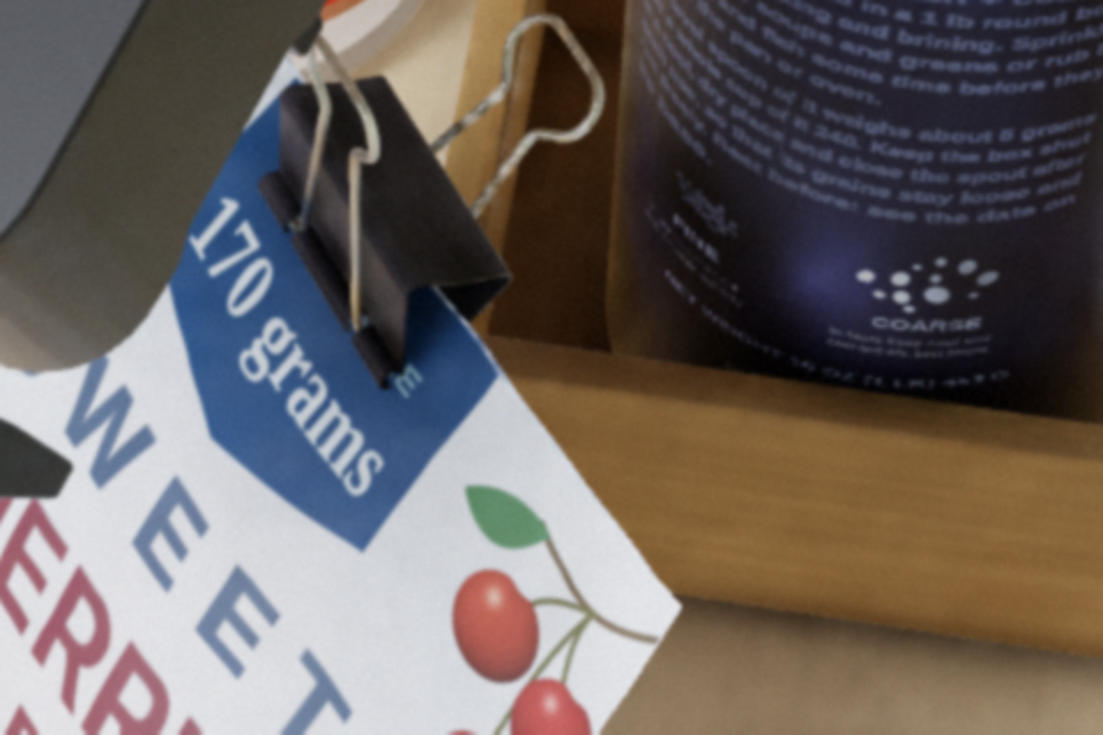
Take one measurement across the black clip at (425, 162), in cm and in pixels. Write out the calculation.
True span ≈ 4.2 cm
Opposite edges: (295, 250), (586, 56)
Apparent span = √((586 - 295)² + (250 - 56)²) = 350 px
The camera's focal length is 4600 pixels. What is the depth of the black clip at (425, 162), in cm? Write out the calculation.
Distance = focal length · true span / apparent span = 4600 · 4.2 / 350 = 55.2 cm
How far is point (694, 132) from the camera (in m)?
0.630
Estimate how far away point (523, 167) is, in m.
0.725
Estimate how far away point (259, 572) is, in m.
0.536
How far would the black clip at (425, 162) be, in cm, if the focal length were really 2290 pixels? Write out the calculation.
Distance = focal length · true span / apparent span = 2290 · 4.2 / 350 = 27.5 cm
